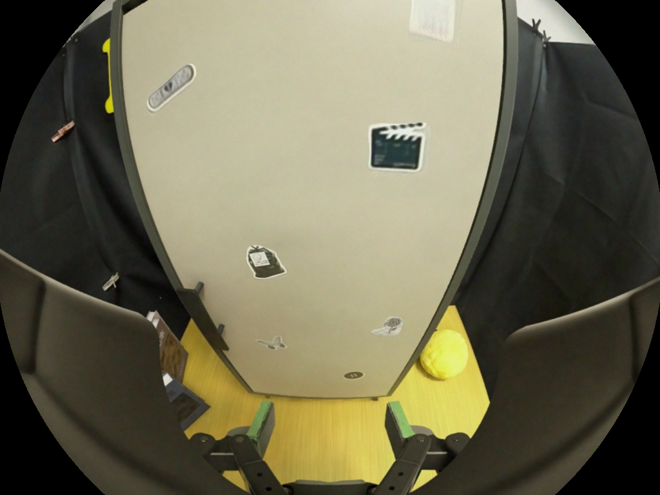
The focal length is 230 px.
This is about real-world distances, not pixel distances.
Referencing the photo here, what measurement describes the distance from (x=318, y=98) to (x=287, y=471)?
812 millimetres

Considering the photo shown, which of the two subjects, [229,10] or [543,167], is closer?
[229,10]

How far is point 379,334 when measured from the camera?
0.33 meters

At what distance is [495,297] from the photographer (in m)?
1.03

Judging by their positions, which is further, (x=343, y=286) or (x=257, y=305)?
(x=257, y=305)

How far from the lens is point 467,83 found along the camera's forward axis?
13.5cm

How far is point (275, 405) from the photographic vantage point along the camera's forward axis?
608 millimetres

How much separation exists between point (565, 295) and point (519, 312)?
0.975 feet

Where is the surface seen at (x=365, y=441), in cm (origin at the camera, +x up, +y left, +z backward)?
(-58.1, -10.5, -51.2)

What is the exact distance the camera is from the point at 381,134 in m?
0.17

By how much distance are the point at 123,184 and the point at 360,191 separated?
0.92 meters

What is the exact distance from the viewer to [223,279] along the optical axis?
10.54 inches

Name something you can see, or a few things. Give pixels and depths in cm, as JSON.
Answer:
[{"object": "yellow ball", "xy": [448, 350], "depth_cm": 64.1}]

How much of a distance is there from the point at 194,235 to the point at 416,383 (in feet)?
2.61

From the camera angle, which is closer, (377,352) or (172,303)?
(377,352)

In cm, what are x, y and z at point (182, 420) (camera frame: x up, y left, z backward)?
(-53.4, 45.7, -46.4)

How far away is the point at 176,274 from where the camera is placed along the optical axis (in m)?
0.27

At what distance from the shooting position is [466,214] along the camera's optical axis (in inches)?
8.26
